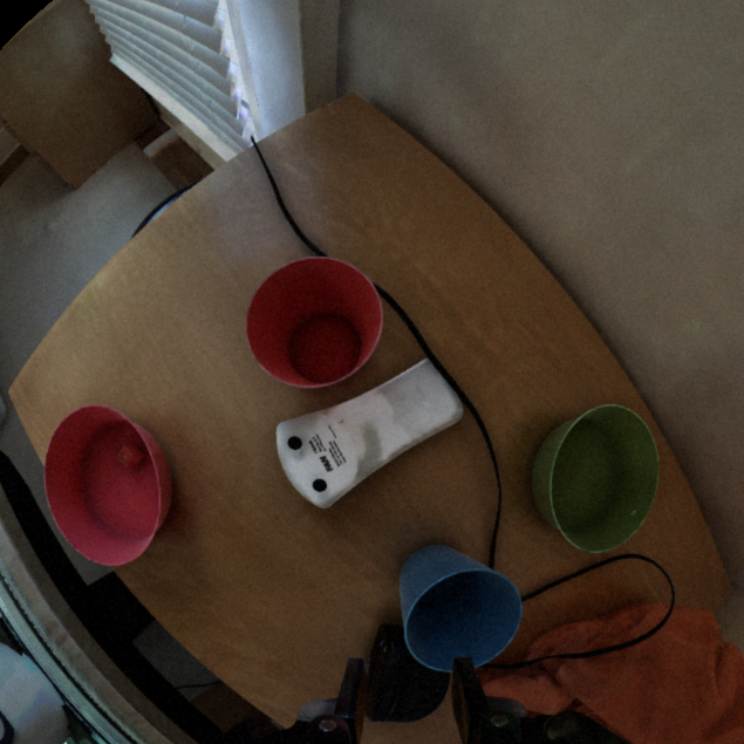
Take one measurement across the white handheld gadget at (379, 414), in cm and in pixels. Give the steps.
True size: about 12.5 cm
Opposite edges: (287, 476), (441, 374)
Apparent size = sqrt((441 - 287)^2 + (476 - 374)^2) = 185 px
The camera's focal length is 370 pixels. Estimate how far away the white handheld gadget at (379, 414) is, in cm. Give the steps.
Depth = focal length * true size / apparent size = 370 * 12.5 / 185 = 25.0 cm
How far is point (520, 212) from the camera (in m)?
0.309
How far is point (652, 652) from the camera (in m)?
0.231
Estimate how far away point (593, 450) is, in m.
0.307
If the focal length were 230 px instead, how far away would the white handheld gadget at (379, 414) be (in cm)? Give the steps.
Depth = focal length * true size / apparent size = 230 * 12.5 / 185 = 15.5 cm
